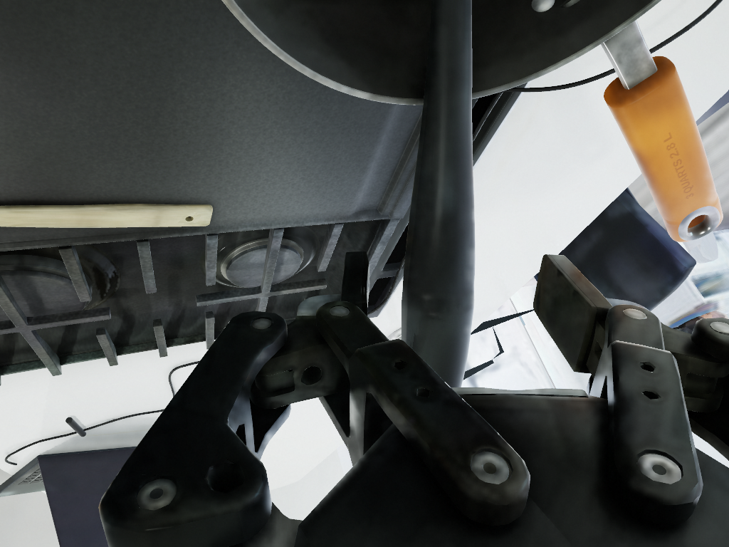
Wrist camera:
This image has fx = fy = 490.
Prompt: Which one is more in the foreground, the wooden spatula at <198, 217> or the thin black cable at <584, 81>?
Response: The nearer to the camera, of the wooden spatula at <198, 217> and the thin black cable at <584, 81>, is the thin black cable.

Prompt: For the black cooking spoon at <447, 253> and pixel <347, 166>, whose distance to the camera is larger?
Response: Of the black cooking spoon at <447, 253> and pixel <347, 166>, the one sitting further away is pixel <347, 166>.

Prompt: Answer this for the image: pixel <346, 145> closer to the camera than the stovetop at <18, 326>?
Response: yes

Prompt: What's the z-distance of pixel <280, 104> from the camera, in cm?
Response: The distance between the lens and pixel <280, 104> is 33.7 cm.

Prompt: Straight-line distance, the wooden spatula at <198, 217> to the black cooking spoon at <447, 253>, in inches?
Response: The estimated distance from the black cooking spoon at <447, 253> to the wooden spatula at <198, 217> is 11.0 in.

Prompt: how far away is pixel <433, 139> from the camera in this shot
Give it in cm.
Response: The depth of pixel <433, 139> is 17.7 cm.

